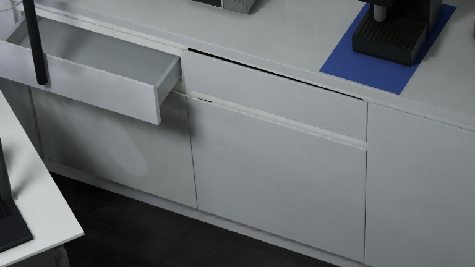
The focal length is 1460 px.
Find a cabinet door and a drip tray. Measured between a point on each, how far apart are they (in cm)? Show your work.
Cabinet door: pixel (324, 209), depth ≈ 460.2 cm
Drip tray: pixel (394, 46), depth ≈ 416.1 cm
Difference across the image ≈ 51.7 cm
Depth difference = 460.2 − 416.1 = 44.1 cm
Distance = √(difference across the image² + depth difference²) = √(51.7² + 44.1²) = 68.0 cm
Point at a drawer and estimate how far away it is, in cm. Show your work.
Pixel: (315, 100)
Opposite edges: (183, 67), (367, 122)
Apparent size = √((367 − 183)² + (122 − 67)²) = 192 px
Actual size ≈ 59.4 cm
Depth = focal length × actual size / apparent size = 1460 × 59.4 / 192 = 451.7 cm
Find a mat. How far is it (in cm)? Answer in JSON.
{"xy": [349, 62], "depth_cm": 422.0}
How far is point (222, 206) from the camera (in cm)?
482.5
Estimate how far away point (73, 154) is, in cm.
499.6
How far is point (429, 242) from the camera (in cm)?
447.8
